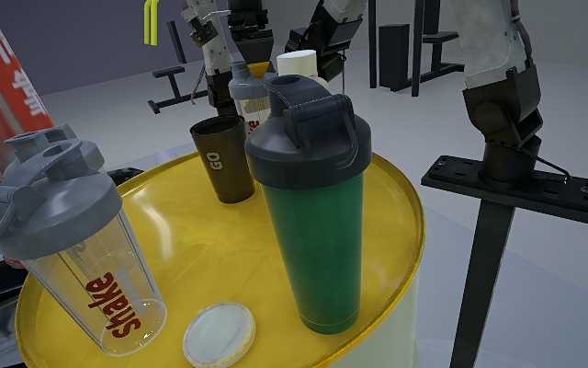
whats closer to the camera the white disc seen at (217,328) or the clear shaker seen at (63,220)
The clear shaker.
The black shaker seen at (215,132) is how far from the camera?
54.6 cm.
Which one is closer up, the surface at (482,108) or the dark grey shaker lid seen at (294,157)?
The dark grey shaker lid seen at (294,157).
